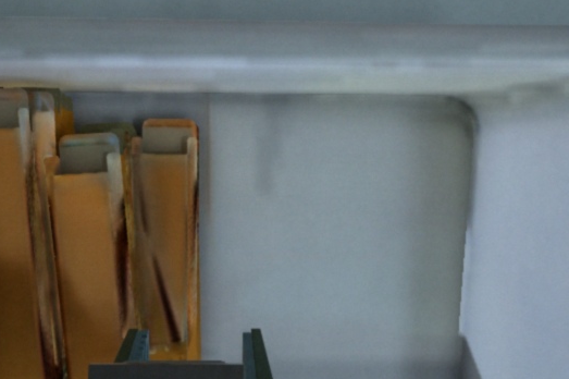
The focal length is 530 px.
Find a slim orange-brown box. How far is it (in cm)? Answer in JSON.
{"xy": [108, 274], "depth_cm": 22.7}
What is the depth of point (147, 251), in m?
0.244
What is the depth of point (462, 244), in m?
0.269
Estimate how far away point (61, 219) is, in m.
0.222
